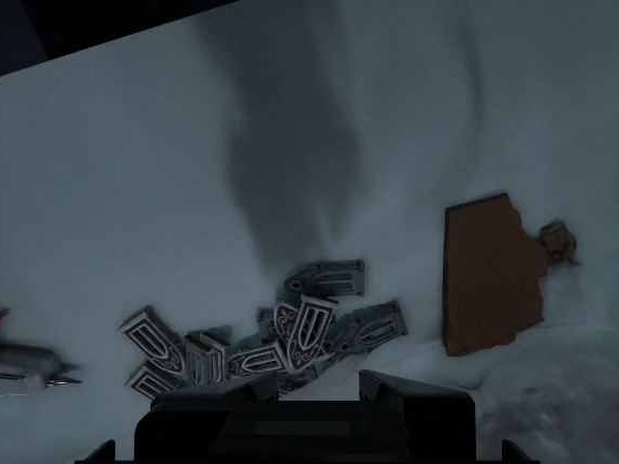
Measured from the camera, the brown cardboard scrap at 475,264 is 26.1 cm away.
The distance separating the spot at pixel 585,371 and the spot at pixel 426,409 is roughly 34.5 cm.
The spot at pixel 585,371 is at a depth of 27.5 cm.
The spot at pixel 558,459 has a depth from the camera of 25.8 cm.
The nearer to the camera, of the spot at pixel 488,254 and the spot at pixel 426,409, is the spot at pixel 426,409.
